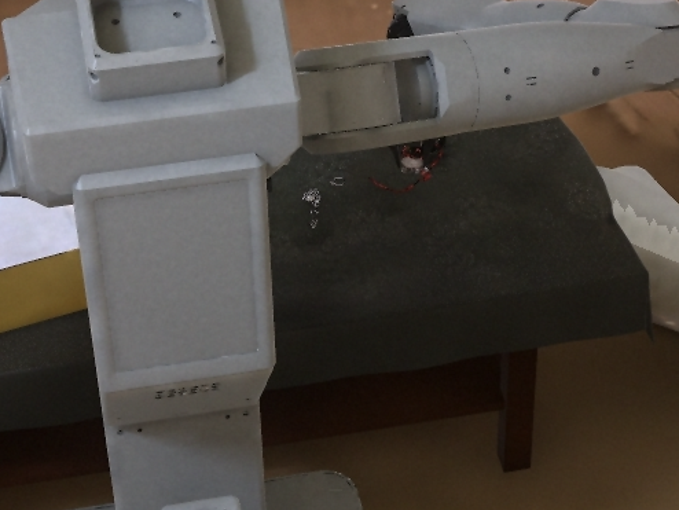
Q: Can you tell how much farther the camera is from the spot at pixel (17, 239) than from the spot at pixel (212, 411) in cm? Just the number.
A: 58
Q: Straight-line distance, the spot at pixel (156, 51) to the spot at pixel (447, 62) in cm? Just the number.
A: 43
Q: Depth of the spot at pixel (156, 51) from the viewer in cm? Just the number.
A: 176
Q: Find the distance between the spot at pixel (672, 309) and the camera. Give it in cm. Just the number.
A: 321
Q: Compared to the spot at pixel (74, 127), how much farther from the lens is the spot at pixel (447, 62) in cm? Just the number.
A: 31
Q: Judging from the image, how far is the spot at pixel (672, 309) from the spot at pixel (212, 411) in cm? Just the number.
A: 119
